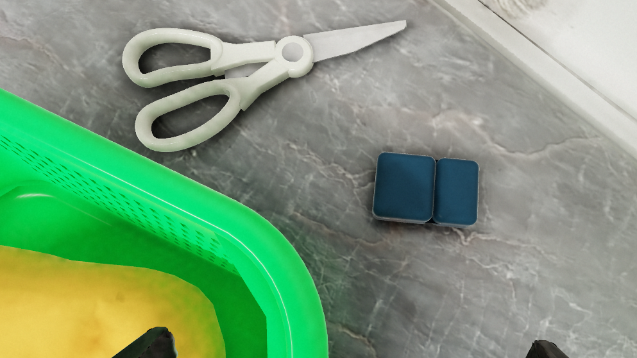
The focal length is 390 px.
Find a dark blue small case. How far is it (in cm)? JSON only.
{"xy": [406, 178], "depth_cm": 23.4}
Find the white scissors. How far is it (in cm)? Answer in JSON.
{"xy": [294, 59], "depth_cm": 26.1}
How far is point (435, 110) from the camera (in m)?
0.27
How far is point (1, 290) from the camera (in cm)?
15.5
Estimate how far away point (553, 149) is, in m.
0.27
